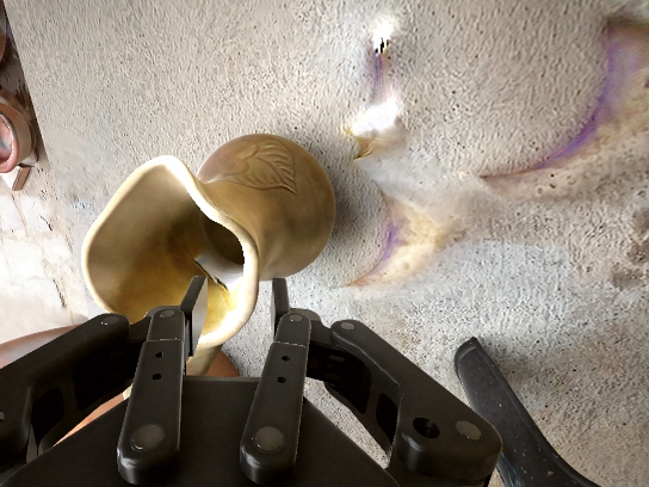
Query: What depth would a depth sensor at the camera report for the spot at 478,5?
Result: 350 millimetres
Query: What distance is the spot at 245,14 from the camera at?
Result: 373 millimetres
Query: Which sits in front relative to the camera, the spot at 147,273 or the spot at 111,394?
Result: The spot at 111,394
